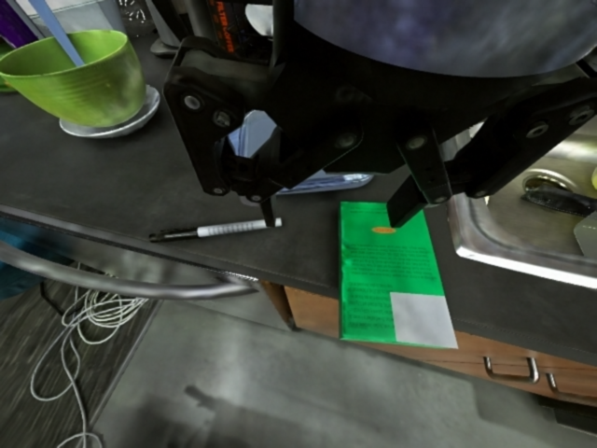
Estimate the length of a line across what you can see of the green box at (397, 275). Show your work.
Physical span ~ 8.4 cm
Opposite edges: (338, 275), (439, 275)
Span in the image = 439 - 338 = 101 px
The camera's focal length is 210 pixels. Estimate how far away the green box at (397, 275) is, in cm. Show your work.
Depth = focal length * physical span / span in the image = 210 * 8.4 / 101 = 17.5 cm
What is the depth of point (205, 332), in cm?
95.9
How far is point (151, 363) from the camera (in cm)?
90.3
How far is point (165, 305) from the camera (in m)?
1.025
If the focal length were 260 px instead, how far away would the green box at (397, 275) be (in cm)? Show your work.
Depth = focal length * physical span / span in the image = 260 * 8.4 / 101 = 21.6 cm
